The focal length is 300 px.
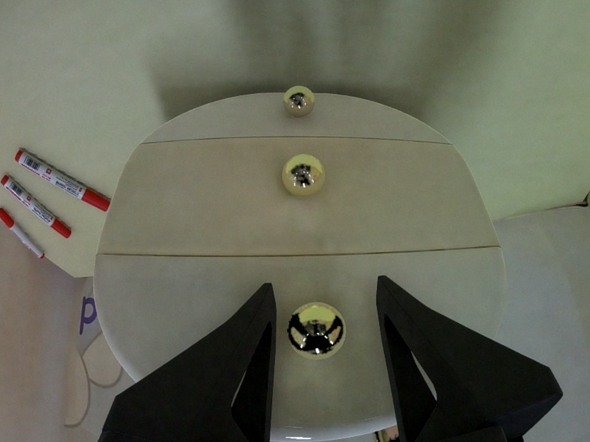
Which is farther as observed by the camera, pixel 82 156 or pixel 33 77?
pixel 82 156

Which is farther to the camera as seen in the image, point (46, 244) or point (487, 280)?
point (46, 244)

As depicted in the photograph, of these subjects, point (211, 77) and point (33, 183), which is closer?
point (211, 77)

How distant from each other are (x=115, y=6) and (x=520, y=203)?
52.3 centimetres

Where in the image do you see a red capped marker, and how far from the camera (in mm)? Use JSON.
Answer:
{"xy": [29, 201], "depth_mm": 306}

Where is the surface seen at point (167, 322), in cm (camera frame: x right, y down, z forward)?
(-5.4, 4.3, 11.5)

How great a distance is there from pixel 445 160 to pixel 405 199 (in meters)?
0.05

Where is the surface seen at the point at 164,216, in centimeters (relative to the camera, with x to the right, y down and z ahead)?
(-6.7, -0.2, 14.5)

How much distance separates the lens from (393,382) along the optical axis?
0.09m

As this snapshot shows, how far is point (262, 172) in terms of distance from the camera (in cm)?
16.2

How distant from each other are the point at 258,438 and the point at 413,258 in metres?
0.10

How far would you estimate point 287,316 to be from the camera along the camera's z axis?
0.12 m

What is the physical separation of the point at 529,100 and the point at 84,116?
0.44 m

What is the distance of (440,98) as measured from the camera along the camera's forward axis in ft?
0.76

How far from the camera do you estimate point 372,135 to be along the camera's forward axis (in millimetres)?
184

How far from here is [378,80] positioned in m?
0.22

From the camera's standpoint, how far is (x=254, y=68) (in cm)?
21.3

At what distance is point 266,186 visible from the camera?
0.16 metres
